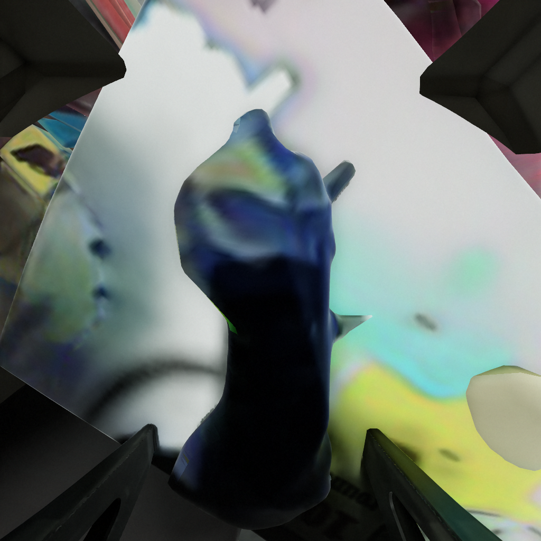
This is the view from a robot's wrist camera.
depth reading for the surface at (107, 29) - 14 centimeters
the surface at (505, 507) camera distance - 8 centimeters
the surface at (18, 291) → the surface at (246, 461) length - 10 centimeters
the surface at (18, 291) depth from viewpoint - 6 centimeters
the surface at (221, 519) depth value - 6 centimeters
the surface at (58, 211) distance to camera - 5 centimeters
